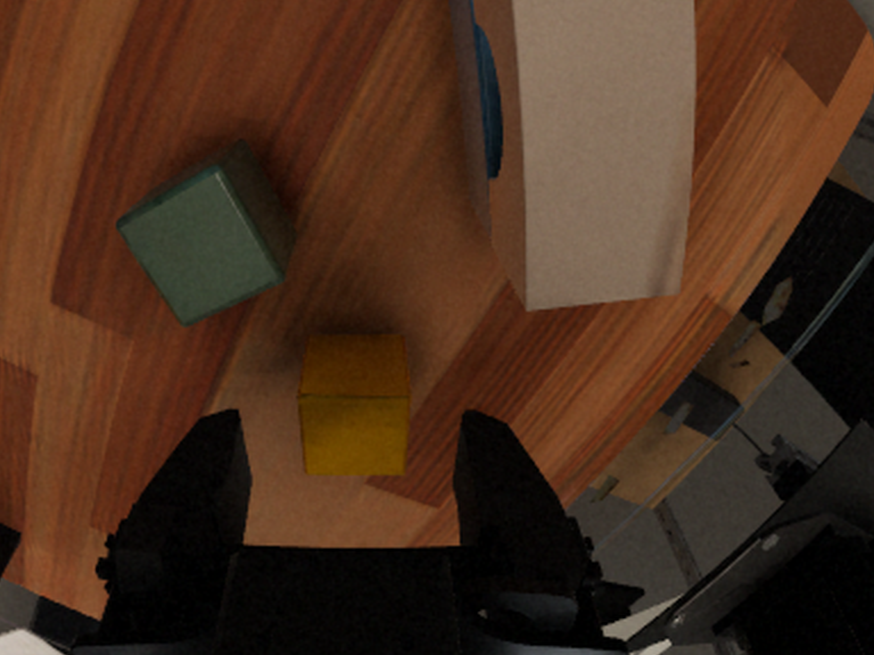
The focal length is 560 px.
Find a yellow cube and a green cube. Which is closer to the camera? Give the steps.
Yellow cube: pixel (360, 424), depth ≈ 14.0 cm
Green cube: pixel (190, 221), depth ≈ 11.3 cm
Compare the depths: 11.3 < 14.0
Closer to the camera: green cube
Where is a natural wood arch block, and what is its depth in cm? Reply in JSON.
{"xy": [624, 64], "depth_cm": 6.9}
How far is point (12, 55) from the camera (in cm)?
11.7
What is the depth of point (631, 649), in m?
0.24
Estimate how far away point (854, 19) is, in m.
0.10
